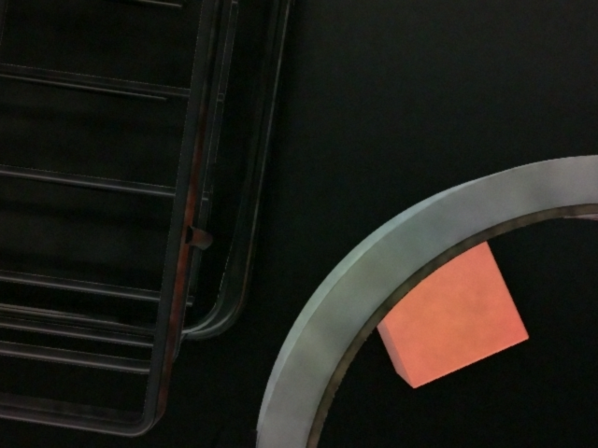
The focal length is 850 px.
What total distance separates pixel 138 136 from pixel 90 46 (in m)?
0.03

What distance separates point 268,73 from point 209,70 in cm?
10.8

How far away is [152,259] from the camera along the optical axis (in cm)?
25.6

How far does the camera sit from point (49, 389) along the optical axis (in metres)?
0.26

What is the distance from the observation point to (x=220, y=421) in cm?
26.4

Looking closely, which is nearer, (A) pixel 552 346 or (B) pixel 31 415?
(B) pixel 31 415

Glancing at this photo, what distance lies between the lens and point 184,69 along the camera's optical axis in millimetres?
260

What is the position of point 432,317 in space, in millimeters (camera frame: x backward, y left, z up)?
(-231, -36, -26)

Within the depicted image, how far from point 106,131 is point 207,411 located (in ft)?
0.30

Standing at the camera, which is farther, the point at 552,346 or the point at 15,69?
the point at 552,346

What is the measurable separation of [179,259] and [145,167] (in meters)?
0.12

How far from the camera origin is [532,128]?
271 mm

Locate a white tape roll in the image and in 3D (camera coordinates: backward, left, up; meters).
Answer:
[444, 234], at (-0.106, -0.018, -0.001)

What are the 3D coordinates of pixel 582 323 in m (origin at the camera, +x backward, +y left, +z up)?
(-0.267, -0.089, -0.031)

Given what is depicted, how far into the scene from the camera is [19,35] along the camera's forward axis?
26.0cm

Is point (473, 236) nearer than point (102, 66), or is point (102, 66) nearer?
point (473, 236)

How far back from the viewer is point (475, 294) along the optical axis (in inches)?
9.10

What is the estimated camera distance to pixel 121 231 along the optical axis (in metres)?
0.26
